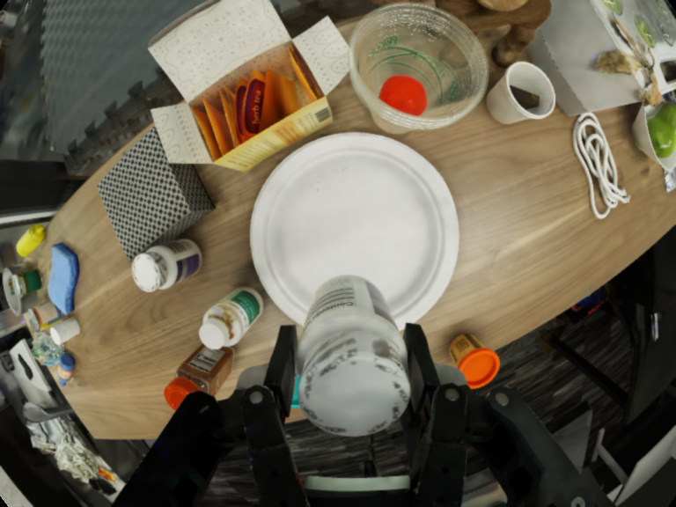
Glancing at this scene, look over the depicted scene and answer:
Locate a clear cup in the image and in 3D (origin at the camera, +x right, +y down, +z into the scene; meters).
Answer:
[450, 62], at (0.090, -0.153, 0.181)

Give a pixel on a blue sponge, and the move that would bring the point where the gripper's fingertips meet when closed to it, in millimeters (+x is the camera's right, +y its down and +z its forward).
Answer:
(63,265), offset (-447, -20, 179)

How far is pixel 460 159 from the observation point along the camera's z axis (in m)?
0.28

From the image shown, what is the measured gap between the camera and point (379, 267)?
0.31 m

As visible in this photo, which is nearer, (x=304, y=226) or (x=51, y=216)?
(x=304, y=226)

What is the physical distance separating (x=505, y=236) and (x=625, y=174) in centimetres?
26.1

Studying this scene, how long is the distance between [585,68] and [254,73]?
33.9 centimetres

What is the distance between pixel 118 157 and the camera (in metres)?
0.30

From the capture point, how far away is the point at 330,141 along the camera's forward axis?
268mm

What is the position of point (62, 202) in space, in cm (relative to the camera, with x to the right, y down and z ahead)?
(-50.1, -9.3, 34.2)

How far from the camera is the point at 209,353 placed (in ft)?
1.01

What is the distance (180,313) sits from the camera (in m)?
0.34

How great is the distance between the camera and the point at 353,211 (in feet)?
0.98

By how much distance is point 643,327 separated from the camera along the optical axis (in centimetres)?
51.7

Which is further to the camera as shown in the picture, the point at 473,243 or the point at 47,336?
the point at 47,336

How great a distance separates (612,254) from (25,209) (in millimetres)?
922

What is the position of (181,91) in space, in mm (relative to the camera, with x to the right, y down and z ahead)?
(-140, -146, 202)

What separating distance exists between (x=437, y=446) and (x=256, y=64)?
290 millimetres

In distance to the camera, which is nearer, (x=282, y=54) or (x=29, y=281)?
(x=282, y=54)
